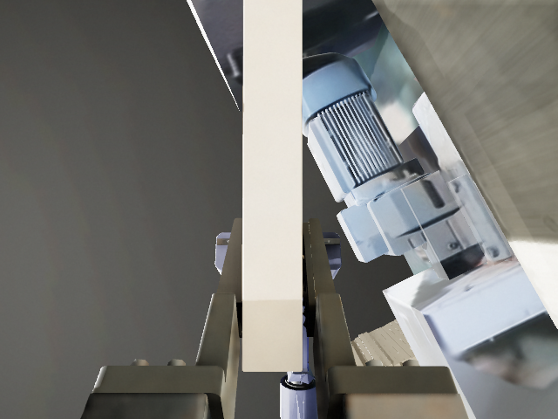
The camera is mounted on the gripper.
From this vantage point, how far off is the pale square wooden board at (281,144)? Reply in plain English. The pale square wooden board at (281,144) has a depth from the camera of 11.2cm.
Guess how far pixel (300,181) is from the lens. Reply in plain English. Relative to the camera, pixel (300,181) sits at a depth of 11.1cm.
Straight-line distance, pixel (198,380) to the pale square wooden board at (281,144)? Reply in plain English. The segment joining pixel (198,380) and the pale square wooden board at (281,144) has a length of 6.1cm.
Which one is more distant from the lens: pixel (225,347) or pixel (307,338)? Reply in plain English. Of pixel (225,347) and pixel (307,338), the camera is farther from pixel (307,338).
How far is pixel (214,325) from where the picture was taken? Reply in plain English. The distance from the camera to pixel (214,325) is 10.3cm.
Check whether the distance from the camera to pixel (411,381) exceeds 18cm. No
